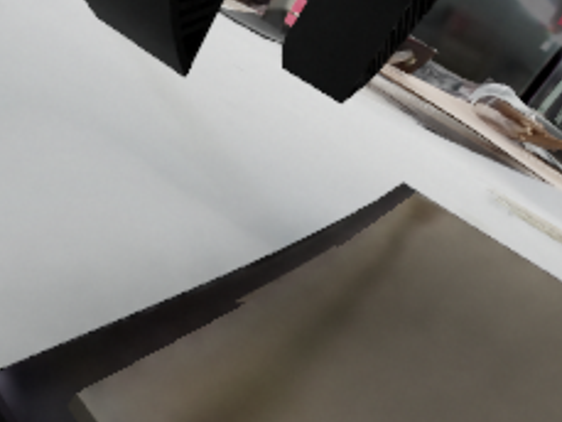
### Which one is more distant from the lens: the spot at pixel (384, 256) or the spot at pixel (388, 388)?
The spot at pixel (384, 256)

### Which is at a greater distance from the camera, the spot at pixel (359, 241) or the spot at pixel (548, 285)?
The spot at pixel (548, 285)

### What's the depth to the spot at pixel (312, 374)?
0.085 m

